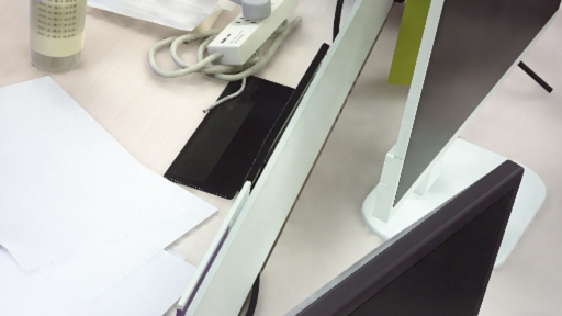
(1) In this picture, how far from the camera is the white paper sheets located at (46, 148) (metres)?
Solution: about 1.49 meters
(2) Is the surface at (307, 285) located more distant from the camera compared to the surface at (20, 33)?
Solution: no
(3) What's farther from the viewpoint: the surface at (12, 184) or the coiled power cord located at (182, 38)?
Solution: the coiled power cord located at (182, 38)
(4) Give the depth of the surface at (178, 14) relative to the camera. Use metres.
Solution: about 1.71 meters
